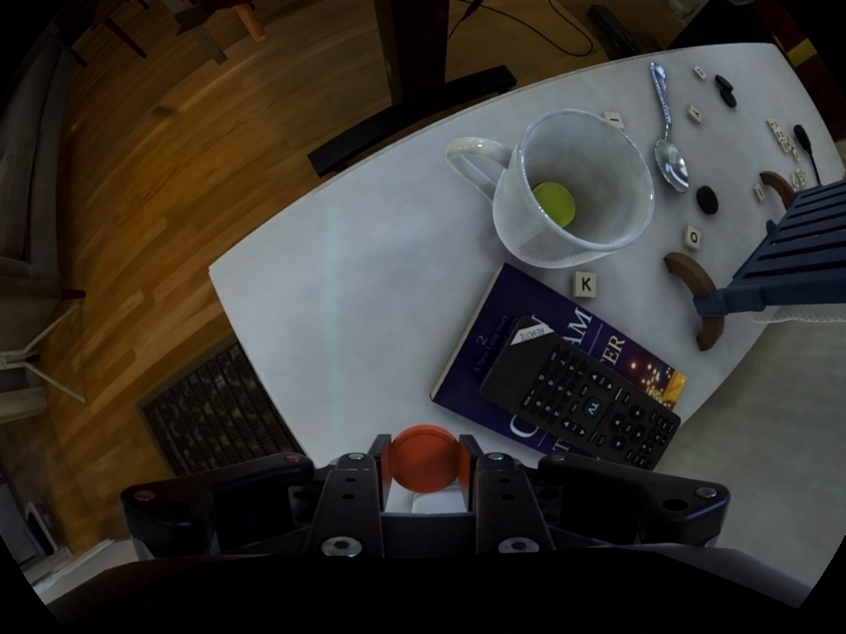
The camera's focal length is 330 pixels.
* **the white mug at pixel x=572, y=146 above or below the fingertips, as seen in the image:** above
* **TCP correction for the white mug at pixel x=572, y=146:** 0.095 m right, 0.174 m up
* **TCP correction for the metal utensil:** 0.253 m right, 0.218 m up
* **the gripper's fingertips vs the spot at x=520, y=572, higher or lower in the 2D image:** higher
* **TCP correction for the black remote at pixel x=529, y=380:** 0.062 m right, 0.029 m up
